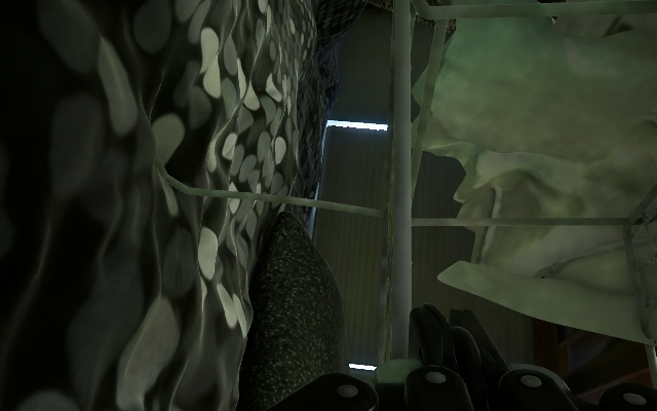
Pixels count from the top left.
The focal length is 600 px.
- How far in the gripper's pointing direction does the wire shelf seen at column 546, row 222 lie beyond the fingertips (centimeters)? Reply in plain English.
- Counting only the direction the gripper points, the wire shelf seen at column 546, row 222 is ahead of the jaw tips by 28 centimeters.
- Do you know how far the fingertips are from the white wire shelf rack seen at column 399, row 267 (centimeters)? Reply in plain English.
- The distance separating the white wire shelf rack seen at column 399, row 267 from the fingertips is 3 centimeters.
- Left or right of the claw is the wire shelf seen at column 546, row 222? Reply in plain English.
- The wire shelf seen at column 546, row 222 lies to the gripper's right.
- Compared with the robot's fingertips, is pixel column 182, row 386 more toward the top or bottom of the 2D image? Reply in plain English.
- Pixel column 182, row 386 is closer to the bottom edge than the robot's fingertips.
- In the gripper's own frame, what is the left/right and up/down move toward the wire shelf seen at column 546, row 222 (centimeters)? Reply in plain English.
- To center the wire shelf seen at column 546, row 222 on the tool axis, the gripper moves 13 centimeters to the right and 4 centimeters down.
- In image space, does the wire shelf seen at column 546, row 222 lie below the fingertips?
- No.
